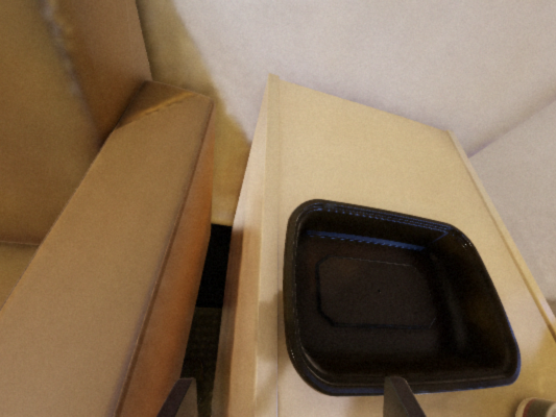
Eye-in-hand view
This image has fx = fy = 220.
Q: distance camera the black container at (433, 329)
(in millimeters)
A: 219 mm
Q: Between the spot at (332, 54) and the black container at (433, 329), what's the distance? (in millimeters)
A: 384 mm
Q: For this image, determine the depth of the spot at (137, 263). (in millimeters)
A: 217 mm
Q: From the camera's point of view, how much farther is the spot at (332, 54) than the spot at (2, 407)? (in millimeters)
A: 175 mm
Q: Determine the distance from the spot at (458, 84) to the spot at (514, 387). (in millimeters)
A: 422 mm
